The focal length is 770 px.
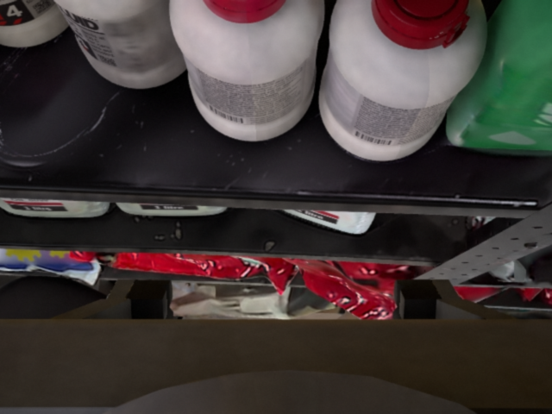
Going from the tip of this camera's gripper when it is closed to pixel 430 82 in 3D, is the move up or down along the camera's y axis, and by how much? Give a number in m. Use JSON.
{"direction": "up", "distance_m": 0.086}

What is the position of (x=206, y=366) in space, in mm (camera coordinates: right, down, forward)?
(-13, 29, 140)

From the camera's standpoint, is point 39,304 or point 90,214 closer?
point 90,214

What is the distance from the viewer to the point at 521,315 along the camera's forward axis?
4.970ft

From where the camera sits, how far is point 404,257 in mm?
778

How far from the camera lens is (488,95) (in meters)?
0.393

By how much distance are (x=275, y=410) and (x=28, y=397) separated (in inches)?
2.73

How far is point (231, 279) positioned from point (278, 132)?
0.665 meters

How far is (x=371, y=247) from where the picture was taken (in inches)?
30.69

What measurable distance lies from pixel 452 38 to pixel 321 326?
0.224 m

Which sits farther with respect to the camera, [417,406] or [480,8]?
[480,8]

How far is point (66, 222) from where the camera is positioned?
2.573 feet

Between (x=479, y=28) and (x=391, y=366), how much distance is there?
264 mm

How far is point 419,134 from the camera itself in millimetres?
440

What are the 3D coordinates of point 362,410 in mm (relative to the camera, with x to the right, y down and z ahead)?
(9, 20, 76)

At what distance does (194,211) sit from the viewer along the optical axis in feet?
2.506

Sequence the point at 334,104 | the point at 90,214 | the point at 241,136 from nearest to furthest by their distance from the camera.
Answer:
the point at 334,104 < the point at 241,136 < the point at 90,214

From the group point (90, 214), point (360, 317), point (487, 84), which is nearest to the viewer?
point (487, 84)

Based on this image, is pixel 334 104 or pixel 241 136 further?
pixel 241 136

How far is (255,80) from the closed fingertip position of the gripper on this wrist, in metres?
0.185

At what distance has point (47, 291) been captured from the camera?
3.649 feet

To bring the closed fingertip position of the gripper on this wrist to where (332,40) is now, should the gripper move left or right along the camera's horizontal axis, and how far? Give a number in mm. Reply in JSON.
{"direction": "right", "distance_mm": 26}

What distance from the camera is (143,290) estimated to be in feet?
0.657

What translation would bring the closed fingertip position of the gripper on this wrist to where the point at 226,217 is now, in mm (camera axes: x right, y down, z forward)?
(-53, -16, 571)

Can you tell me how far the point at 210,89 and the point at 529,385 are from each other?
302 millimetres

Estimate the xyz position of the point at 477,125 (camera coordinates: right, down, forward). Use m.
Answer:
(0.113, -0.046, 0.430)

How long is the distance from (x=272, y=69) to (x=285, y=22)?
2.4 centimetres
